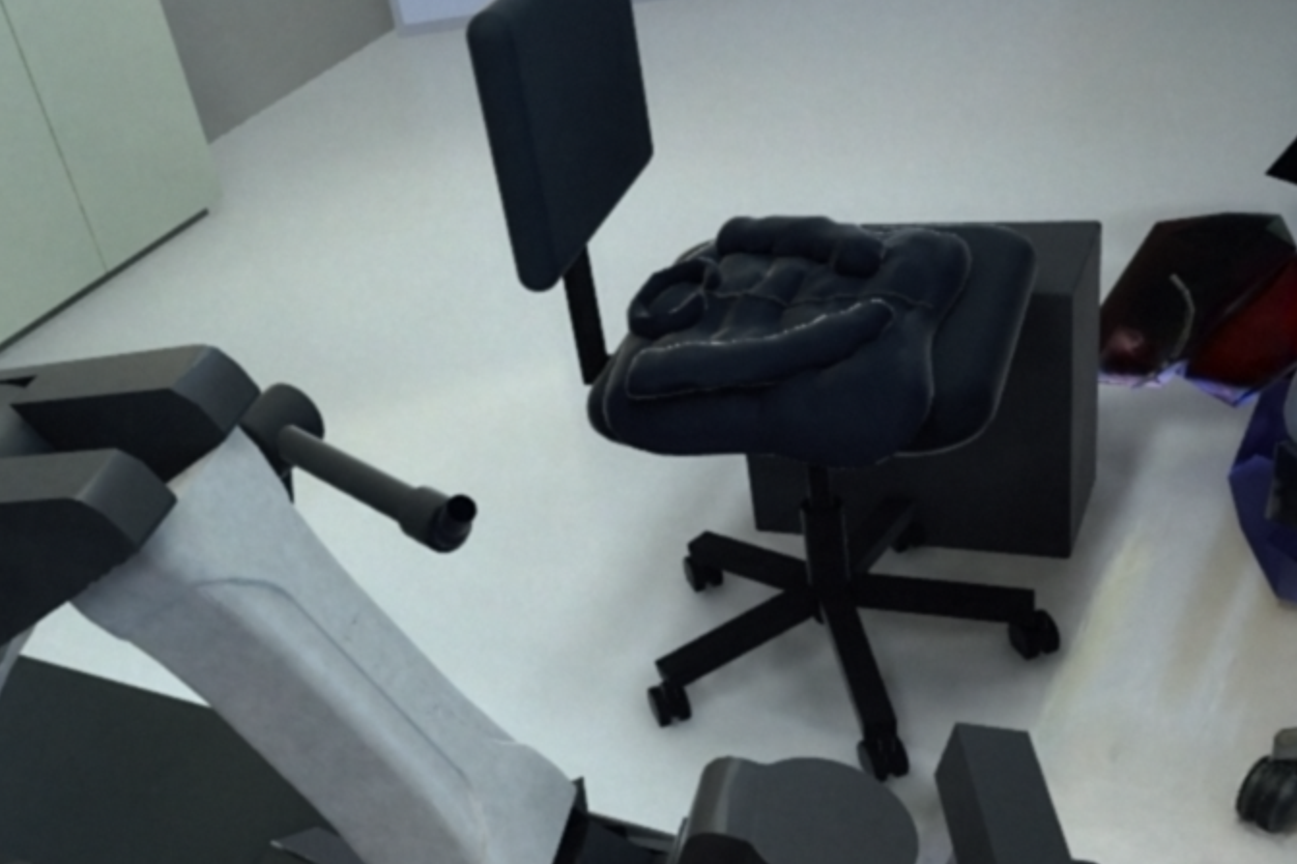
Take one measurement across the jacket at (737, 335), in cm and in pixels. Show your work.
Physical size ~ 33.3 cm
Edges: (628, 327), (929, 349)
Apparent size = sqrt((929 - 628)**2 + (349 - 327)**2) = 302 px
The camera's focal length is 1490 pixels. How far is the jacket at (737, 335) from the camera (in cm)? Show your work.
Depth = focal length * physical size / apparent size = 1490 * 33.3 / 302 = 164.3 cm
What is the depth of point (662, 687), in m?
1.936
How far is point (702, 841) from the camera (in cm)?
46.9
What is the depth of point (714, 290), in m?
1.724
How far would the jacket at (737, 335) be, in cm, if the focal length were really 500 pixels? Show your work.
Depth = focal length * physical size / apparent size = 500 * 33.3 / 302 = 55.1 cm
